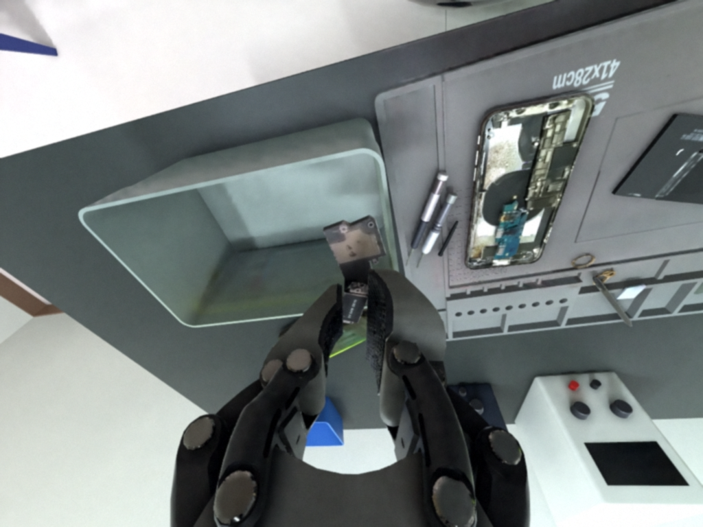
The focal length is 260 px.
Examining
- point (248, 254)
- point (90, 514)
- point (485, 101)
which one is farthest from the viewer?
point (90, 514)

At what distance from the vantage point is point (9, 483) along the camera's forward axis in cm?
72.7

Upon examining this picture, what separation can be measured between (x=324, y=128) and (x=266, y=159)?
0.062 metres

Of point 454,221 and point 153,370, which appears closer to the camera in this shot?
point 454,221

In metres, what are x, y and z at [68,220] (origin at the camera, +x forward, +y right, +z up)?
(0.250, -0.277, 0.042)

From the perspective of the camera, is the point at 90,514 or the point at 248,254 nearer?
the point at 248,254

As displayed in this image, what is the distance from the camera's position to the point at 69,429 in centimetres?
81.9

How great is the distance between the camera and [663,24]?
145 mm

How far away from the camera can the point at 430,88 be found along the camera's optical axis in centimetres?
16.9

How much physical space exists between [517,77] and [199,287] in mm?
275

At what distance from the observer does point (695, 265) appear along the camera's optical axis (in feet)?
0.822

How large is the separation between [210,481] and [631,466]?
1.562 feet

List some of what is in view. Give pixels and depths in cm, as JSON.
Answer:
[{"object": "precision screwdriver", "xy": [432, 237], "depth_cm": 23.0}, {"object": "disassembled smartphone", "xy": [531, 163], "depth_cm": 19.3}, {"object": "bench power supply", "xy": [592, 429], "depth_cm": 33.6}]

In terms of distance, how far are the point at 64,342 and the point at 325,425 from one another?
55.19 inches

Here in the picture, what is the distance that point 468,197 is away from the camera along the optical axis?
0.215 meters

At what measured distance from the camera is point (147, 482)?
25.61 inches

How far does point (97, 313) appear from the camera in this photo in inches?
13.54

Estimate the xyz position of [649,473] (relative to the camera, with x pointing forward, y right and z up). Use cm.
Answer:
(29.5, 34.5, -24.3)
